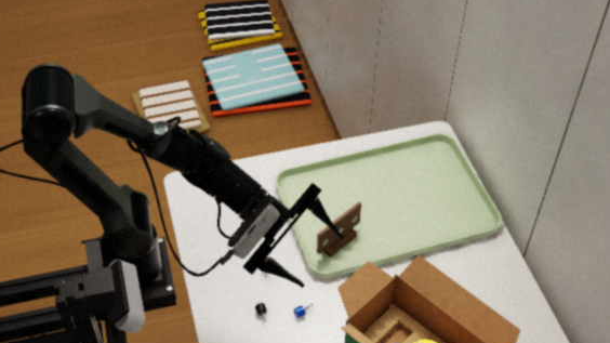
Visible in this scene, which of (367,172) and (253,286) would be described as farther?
(367,172)

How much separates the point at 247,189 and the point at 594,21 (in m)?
0.55

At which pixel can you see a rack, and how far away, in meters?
(323, 243), 1.526 meters

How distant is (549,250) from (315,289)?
0.41 m

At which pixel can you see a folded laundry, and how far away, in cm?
(257, 100), 287.0 cm

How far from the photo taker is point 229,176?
1.27m

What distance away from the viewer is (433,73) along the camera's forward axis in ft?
6.05

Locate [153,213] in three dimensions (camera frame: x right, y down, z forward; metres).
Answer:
(-0.457, 0.127, 2.594)

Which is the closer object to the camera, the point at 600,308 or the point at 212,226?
the point at 600,308

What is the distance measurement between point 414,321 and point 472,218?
0.27m

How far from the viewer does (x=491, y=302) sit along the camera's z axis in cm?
149.2

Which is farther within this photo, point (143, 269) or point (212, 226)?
point (212, 226)

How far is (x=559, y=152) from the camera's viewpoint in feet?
4.49

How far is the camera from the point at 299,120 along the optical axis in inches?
112.88

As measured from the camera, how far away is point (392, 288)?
143.8 cm

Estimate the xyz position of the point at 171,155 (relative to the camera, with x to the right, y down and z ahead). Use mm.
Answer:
(-191, -23, 1235)

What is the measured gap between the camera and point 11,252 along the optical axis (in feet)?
8.18

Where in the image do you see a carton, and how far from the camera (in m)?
[455, 321], 1.364 m

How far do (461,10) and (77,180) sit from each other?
31.63 inches

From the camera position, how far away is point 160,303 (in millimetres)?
1462
